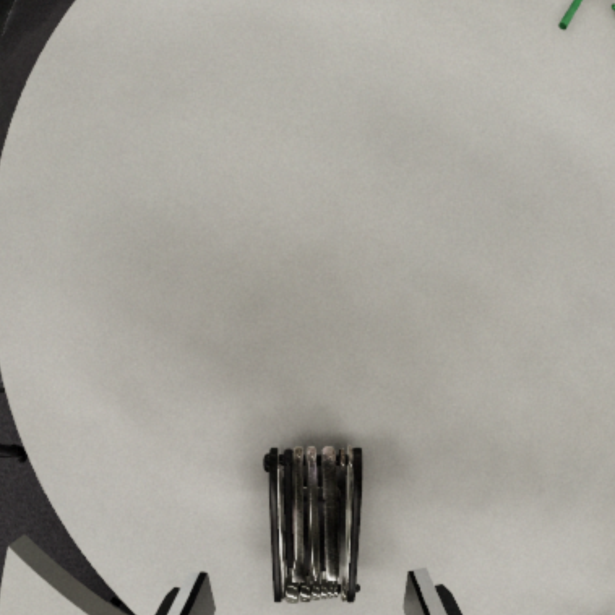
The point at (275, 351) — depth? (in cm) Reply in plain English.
Somewhere near 17.2 cm.
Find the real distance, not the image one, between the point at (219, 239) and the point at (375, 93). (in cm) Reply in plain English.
About 12.0 cm, straight-line.
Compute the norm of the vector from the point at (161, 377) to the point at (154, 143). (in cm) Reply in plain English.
~13.0 cm
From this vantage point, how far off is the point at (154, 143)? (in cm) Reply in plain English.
It's 18.0 cm away.
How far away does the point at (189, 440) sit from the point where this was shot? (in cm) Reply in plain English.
17.1 cm, roughly.
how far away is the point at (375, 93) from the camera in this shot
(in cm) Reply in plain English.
Estimated at 17.8 cm.
